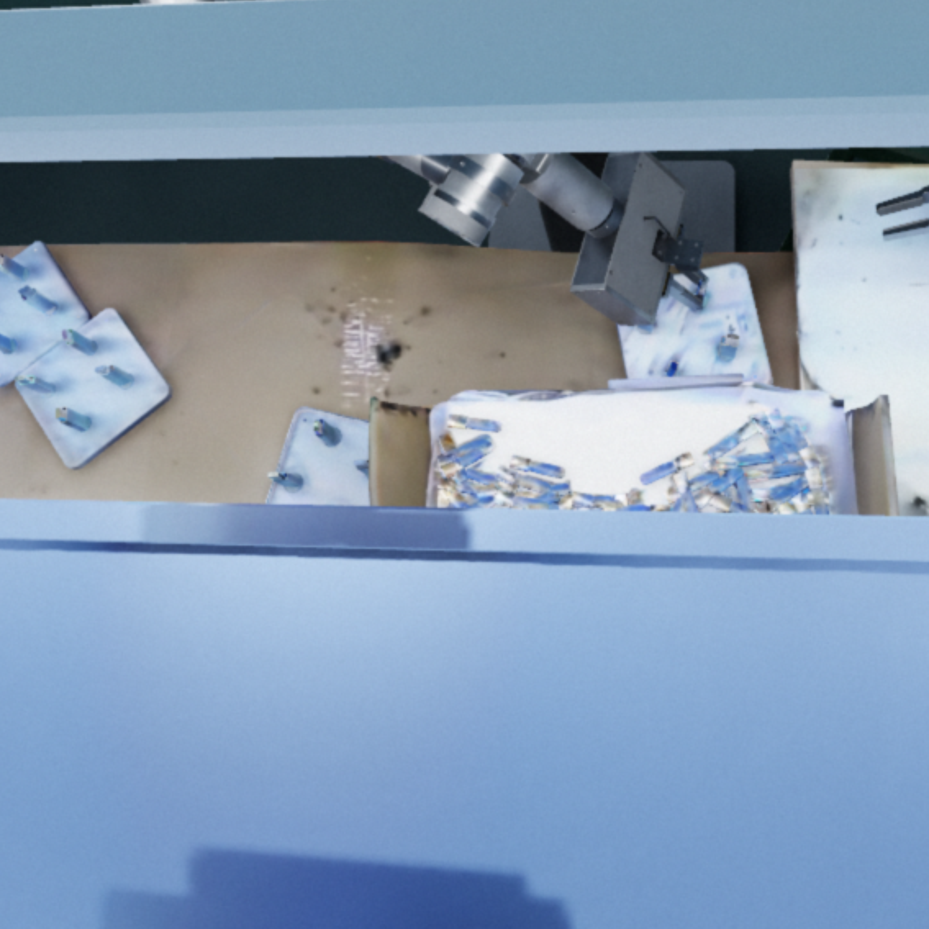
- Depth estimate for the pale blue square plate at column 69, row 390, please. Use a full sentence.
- The distance from the camera to the pale blue square plate at column 69, row 390 comes out to 113.1 centimetres.
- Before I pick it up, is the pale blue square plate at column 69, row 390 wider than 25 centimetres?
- No.
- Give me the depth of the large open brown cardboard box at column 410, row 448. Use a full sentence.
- From the viewpoint of this photo, the large open brown cardboard box at column 410, row 448 is 87.2 centimetres away.
